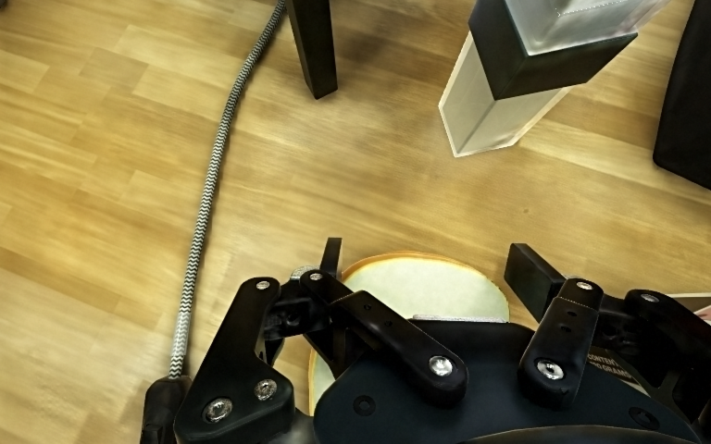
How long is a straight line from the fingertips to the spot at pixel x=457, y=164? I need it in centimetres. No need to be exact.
8cm
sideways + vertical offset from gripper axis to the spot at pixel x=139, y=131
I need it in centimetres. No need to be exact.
left: 20cm and up: 6cm
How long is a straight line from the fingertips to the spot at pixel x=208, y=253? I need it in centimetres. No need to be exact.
14cm
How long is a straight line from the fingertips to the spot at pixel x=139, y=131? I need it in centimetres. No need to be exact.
22cm
